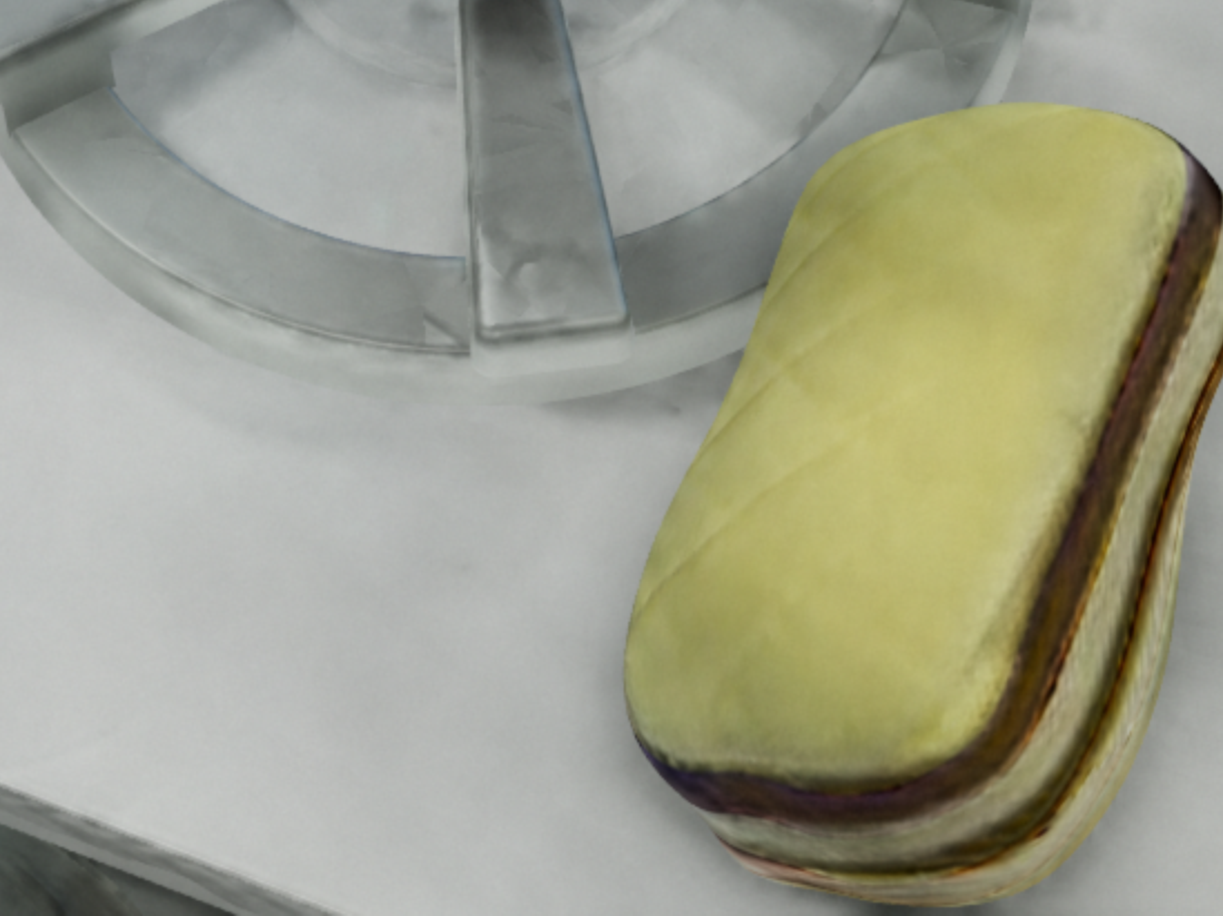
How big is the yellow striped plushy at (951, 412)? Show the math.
Physical size ≈ 8.8 cm
Edges: (839, 895), (1023, 102)
Size in pixels = sqrt((1023 - 839)^2 + (895 - 102)^2) = 814 px
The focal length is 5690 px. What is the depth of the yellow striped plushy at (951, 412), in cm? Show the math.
Distance = focal length * physical size / size in pixels = 5690 * 8.8 / 814 = 61.5 cm
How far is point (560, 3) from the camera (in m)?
0.651
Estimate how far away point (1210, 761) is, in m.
0.629
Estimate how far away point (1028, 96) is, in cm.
67.0
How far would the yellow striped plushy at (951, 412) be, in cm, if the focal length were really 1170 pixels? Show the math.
Distance = focal length * physical size / size in pixels = 1170 * 8.8 / 814 = 12.6 cm
